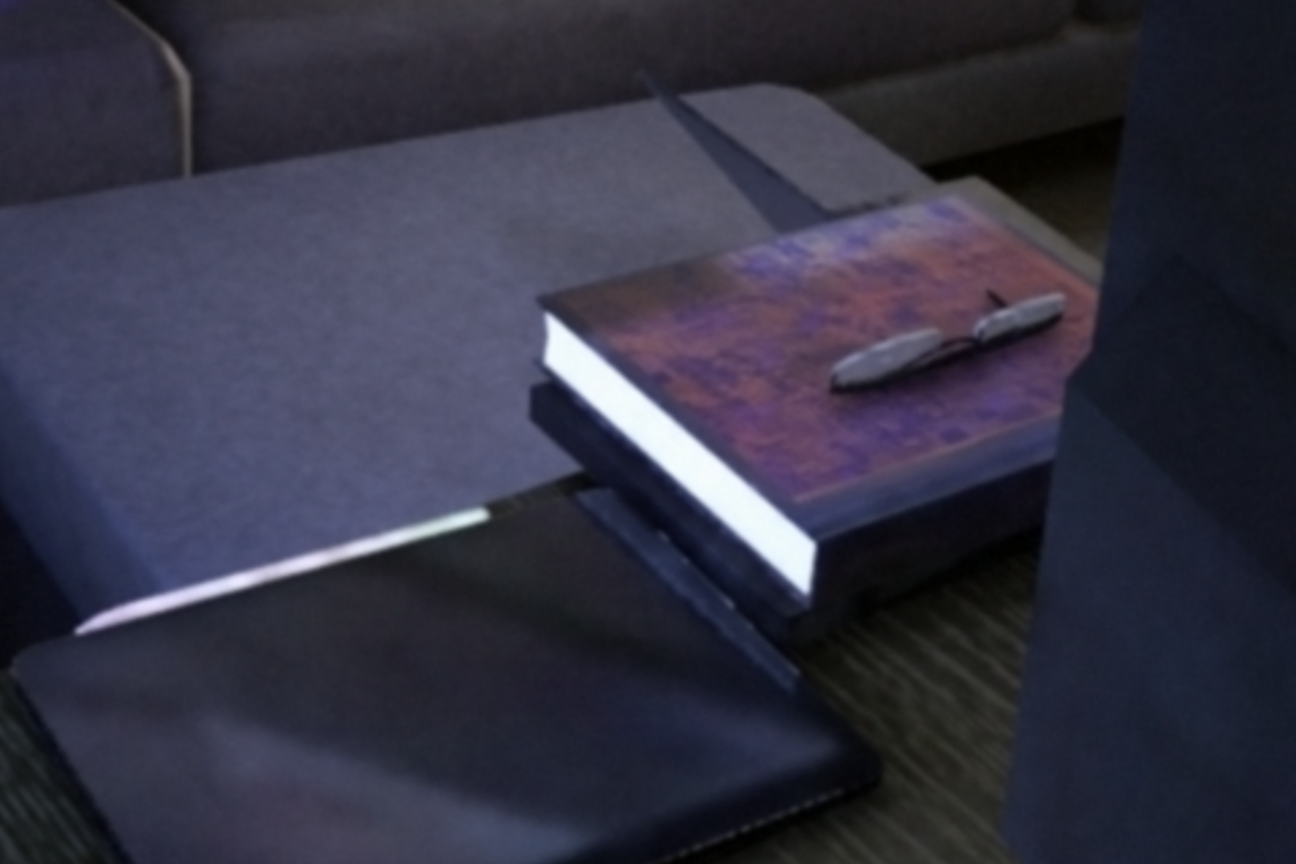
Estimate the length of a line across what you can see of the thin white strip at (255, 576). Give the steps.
Actual size ~ 16.2 cm
Edges: (81, 625), (488, 511)
Apparent size = sqrt((488 - 81)**2 + (625 - 511)**2) = 423 px
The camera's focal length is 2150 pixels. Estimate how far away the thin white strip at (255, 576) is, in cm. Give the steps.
Depth = focal length * actual size / apparent size = 2150 * 16.2 / 423 = 82.3 cm
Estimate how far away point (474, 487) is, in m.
1.380
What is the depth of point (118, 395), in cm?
140.8
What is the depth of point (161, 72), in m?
1.768
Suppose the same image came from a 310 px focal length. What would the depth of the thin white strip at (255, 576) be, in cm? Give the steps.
Depth = focal length * actual size / apparent size = 310 * 16.2 / 423 = 11.9 cm
